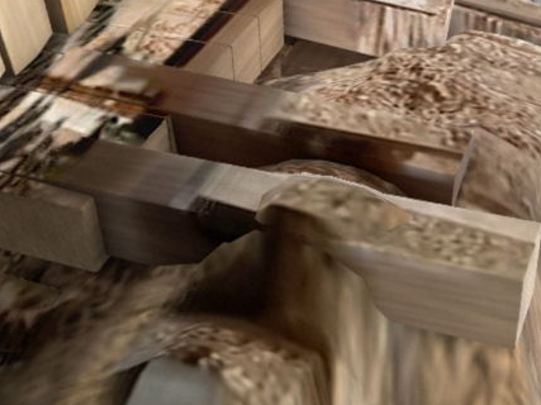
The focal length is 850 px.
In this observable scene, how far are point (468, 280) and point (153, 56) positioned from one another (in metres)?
0.367

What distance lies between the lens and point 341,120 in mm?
634

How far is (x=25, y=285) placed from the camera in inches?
24.14

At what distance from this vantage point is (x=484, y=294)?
1.576 feet

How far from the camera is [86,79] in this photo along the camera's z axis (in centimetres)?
69.7

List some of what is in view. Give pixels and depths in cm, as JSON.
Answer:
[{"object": "wooden beam", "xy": [134, 203], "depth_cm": 56.5}]

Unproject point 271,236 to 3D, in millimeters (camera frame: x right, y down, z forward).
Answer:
(1, 21, 528)

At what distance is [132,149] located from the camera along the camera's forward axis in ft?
2.005

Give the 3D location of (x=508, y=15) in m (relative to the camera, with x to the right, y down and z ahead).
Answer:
(0.239, -0.187, 0.844)

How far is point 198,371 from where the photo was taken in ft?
1.556

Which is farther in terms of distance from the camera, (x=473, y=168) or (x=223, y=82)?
(x=223, y=82)

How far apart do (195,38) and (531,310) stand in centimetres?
37.0

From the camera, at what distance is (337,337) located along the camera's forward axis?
0.534 metres

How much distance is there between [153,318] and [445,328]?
0.604ft

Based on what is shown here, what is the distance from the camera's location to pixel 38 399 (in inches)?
20.40

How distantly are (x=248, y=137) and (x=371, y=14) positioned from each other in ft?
0.809

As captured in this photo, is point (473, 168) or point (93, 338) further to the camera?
point (473, 168)
